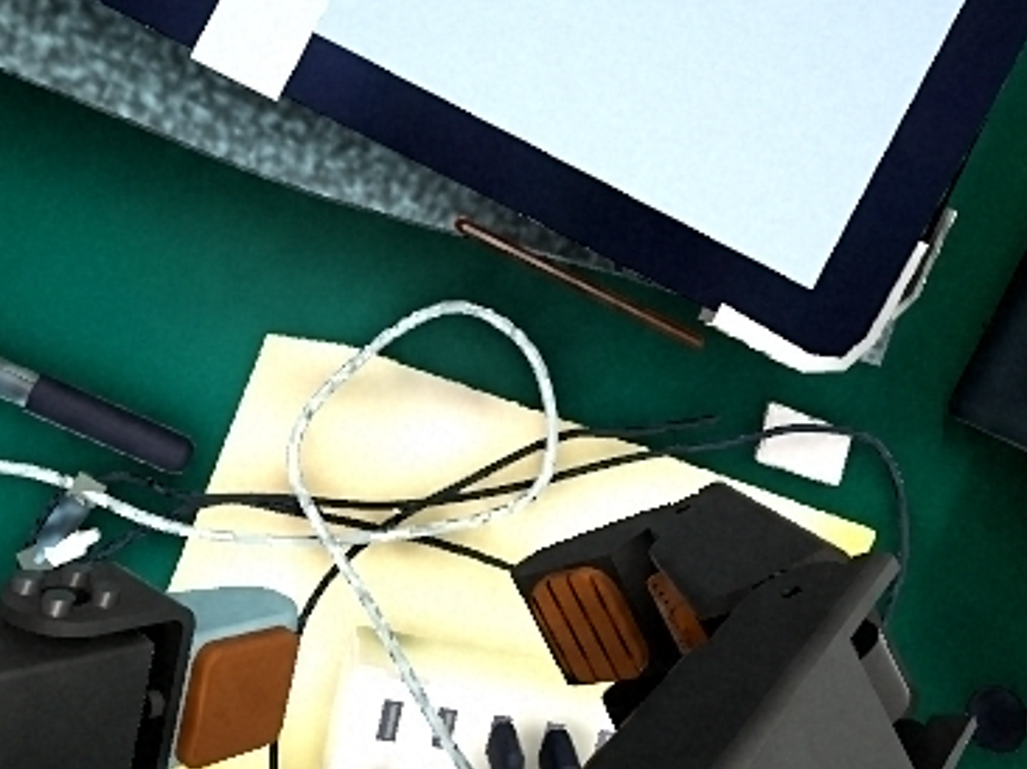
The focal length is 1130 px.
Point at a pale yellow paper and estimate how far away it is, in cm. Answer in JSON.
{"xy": [380, 430], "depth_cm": 30.5}
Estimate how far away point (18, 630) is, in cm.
14.2
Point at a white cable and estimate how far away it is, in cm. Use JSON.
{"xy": [310, 509], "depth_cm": 29.3}
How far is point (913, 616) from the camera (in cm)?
34.0
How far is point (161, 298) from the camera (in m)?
0.294
